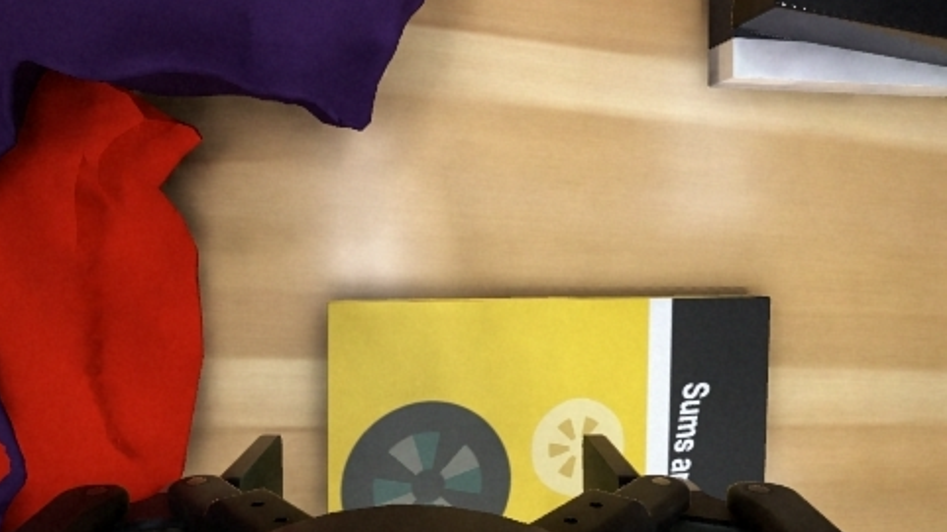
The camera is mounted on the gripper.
point (885, 370) forward distance from tips along the gripper's pointing direction = 11 cm.
the book at (755, 53) observed depth = 26 cm.
the book at (755, 53) lateral offset relative to the gripper = Right 13 cm.
point (885, 370) horizontal side vs hand = Right.
fingertips → point (898, 450) = 25 cm.
gripper advance to level with point (845, 105) = 10 cm.
